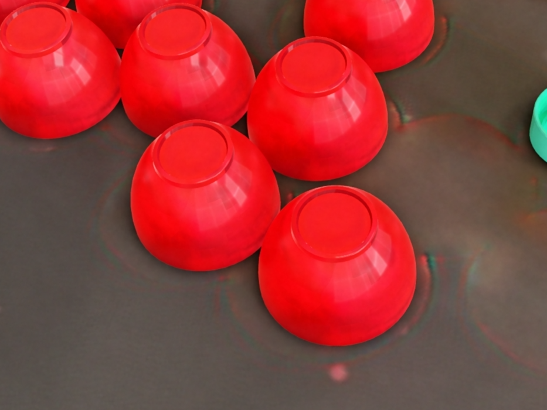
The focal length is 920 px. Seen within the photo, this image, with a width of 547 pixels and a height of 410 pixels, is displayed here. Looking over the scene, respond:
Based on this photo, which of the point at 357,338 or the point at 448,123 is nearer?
the point at 357,338

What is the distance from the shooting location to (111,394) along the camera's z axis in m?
0.229

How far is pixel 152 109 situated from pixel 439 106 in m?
0.084

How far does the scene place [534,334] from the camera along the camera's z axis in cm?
22.8

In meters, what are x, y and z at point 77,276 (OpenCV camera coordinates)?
(-0.053, 0.019, 0.249)

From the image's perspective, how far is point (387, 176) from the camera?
25.9 centimetres

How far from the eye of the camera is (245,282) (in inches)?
9.58

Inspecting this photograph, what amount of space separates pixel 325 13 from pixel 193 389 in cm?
11.9

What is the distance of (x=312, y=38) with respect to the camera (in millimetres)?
255

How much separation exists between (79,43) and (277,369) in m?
0.112

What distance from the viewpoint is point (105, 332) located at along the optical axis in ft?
0.783

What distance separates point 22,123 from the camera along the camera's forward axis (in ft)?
0.897

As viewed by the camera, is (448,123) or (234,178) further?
(448,123)

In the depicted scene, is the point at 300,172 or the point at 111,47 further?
the point at 111,47

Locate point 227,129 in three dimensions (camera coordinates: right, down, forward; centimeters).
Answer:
(-1.2, -2.0, 24.4)

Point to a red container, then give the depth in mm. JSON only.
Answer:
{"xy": [367, 276], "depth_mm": 218}

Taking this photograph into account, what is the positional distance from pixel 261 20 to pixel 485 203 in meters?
0.098

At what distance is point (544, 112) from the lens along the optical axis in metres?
0.265
